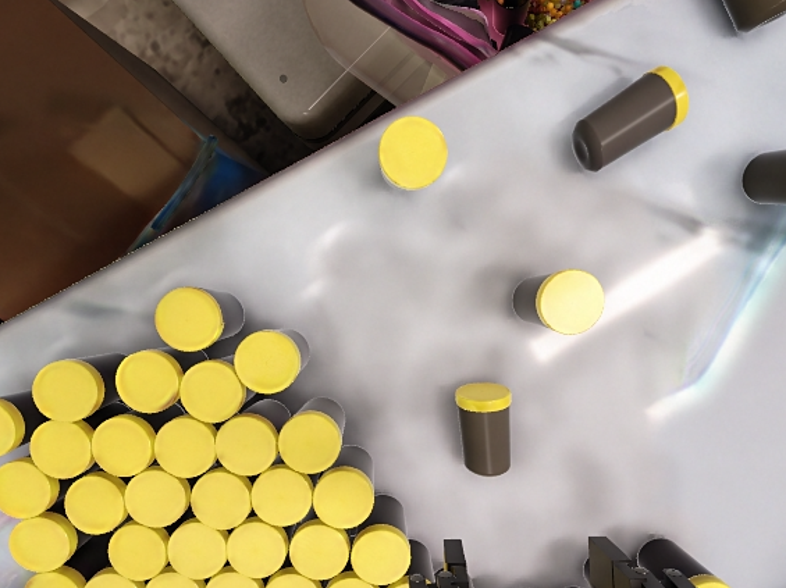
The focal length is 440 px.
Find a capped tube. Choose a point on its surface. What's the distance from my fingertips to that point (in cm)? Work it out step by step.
Where the fingertips would meet: pixel (527, 563), depth: about 17.4 cm
Capped tube: pixel (477, 416), depth: about 24.3 cm
Forward = object depth - fingertip depth = 24.3 - 17.4 = 6.9 cm
Right of the fingertips: about -0.9 cm
Down from the fingertips: about -4.4 cm
Distance = sqrt(forward^2 + right^2 + down^2) = sqrt(6.9^2 + (-0.9)^2 + (-4.4)^2) = 8.2 cm
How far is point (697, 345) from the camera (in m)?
0.265
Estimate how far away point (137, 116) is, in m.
0.638
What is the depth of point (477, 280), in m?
0.260
